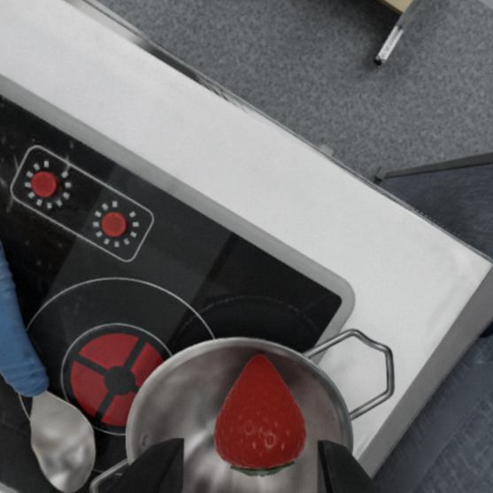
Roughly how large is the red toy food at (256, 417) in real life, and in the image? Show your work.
Actual size: about 3.9 cm
Opposite edges: (225, 399), (304, 446)
Size in pixels = sqrt((304 - 225)^2 + (446 - 399)^2) = 92 px
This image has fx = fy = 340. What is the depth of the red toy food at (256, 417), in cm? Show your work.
Depth = focal length * actual size / size in pixels = 340 * 3.9 / 92 = 14.4 cm
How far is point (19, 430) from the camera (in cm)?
17.9
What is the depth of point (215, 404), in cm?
17.5
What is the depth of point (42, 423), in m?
0.175
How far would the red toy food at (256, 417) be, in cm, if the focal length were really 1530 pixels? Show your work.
Depth = focal length * actual size / size in pixels = 1530 * 3.9 / 92 = 64.9 cm
